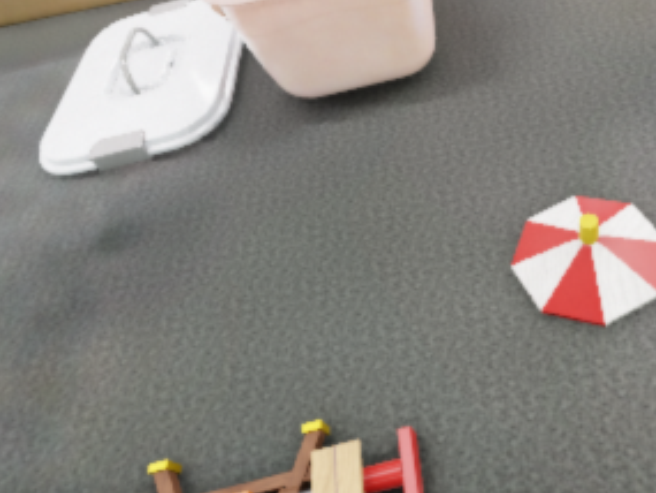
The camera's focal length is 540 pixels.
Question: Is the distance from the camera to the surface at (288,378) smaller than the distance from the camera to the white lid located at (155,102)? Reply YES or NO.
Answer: YES.

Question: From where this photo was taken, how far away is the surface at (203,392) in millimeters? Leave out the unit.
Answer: 451

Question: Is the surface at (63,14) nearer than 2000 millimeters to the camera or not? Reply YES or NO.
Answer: YES.

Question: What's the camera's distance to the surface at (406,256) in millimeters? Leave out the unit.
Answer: 451

